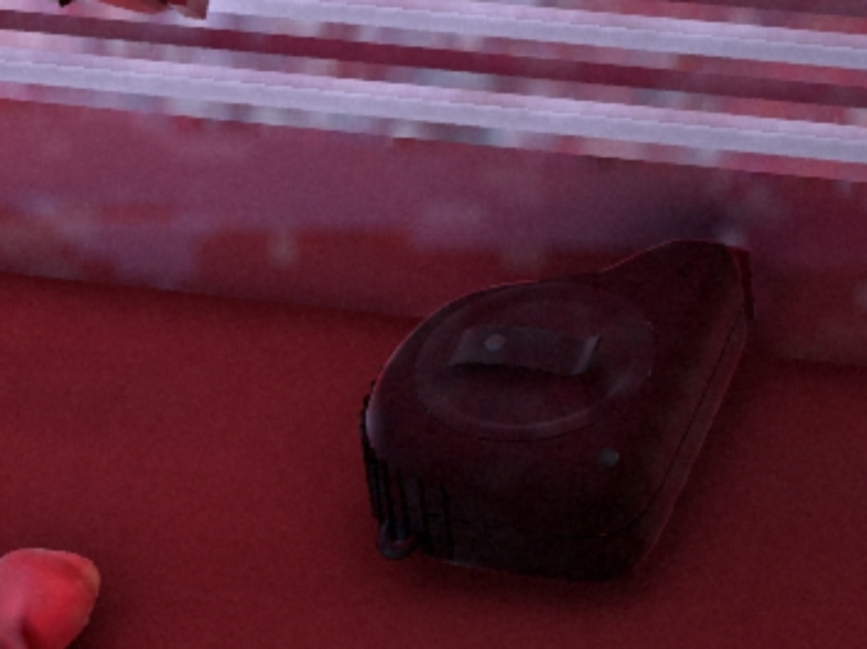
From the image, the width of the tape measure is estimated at 7.1 cm.
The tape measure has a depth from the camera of 101.0 cm.
